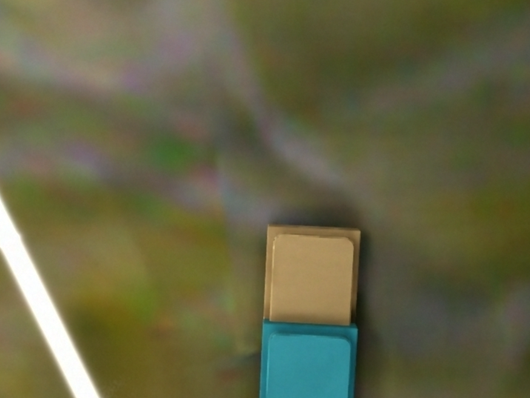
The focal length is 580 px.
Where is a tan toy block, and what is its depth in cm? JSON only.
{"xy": [309, 273], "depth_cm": 9.7}
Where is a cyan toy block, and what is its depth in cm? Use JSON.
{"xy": [292, 372], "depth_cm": 9.5}
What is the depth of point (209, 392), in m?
0.104
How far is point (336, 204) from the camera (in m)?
0.101
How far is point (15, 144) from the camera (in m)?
0.102
